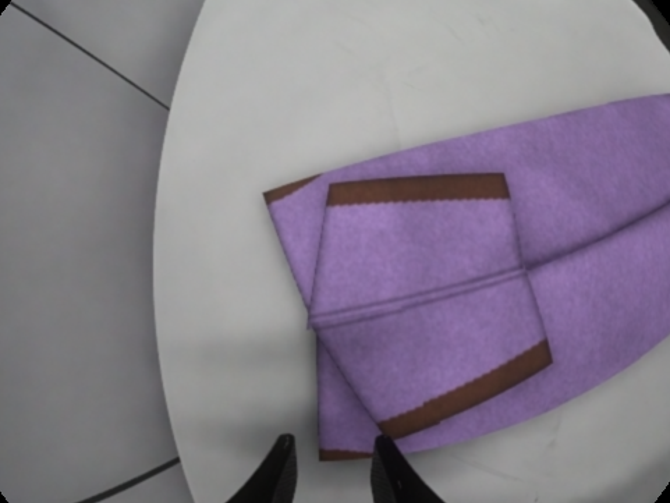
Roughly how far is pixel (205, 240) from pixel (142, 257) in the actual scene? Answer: 10.0 centimeters
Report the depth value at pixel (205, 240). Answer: 18.6 centimeters
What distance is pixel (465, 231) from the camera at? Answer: 12.6 centimeters
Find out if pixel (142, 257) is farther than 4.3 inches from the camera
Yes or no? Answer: Yes
